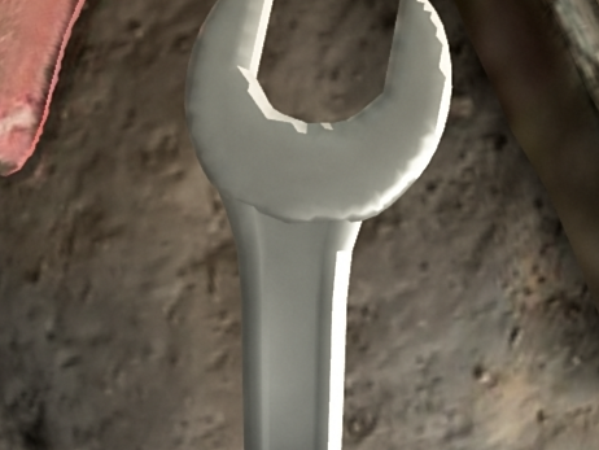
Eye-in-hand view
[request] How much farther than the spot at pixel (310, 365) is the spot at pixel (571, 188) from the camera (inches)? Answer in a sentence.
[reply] Along the optical axis, the spot at pixel (571, 188) is offset behind the spot at pixel (310, 365) by 1.2 inches.
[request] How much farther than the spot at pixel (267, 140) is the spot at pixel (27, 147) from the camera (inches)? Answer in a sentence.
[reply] Along the optical axis, the spot at pixel (27, 147) is offset behind the spot at pixel (267, 140) by 1.4 inches.
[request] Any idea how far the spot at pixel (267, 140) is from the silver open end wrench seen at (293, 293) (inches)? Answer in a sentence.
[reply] A straight line from the spot at pixel (267, 140) to the silver open end wrench seen at (293, 293) would be 1.0 inches long.
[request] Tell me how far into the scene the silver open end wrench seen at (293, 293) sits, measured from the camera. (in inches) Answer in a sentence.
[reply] The camera is separated from the silver open end wrench seen at (293, 293) by 3.4 inches.
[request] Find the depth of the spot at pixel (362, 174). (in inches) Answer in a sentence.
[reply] In this image, the depth of the spot at pixel (362, 174) is roughly 3.3 inches.
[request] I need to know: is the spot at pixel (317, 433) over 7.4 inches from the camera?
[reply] no
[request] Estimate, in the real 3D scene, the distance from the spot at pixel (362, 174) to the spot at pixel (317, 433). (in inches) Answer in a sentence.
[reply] In the real scene, the spot at pixel (362, 174) and the spot at pixel (317, 433) are separated by 1.7 inches, point to point.
